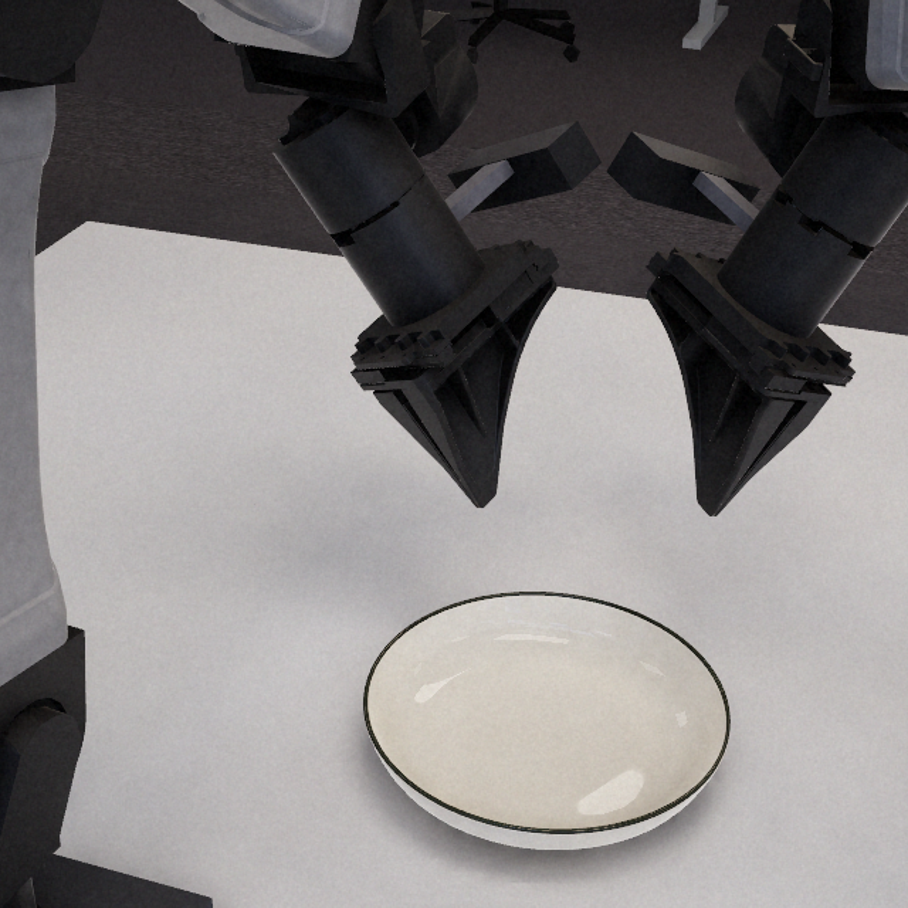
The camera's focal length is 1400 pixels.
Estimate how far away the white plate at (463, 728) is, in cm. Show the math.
Real size ≈ 18.0 cm
Opposite edges: (364, 720), (730, 720)
Size in pixels = 730 - 364 = 366 px
Depth = focal length × real size / size in pixels = 1400 × 18.0 / 366 = 68.9 cm
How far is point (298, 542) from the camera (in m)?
0.861
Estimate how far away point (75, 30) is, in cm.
40.7
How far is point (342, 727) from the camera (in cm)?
71.7
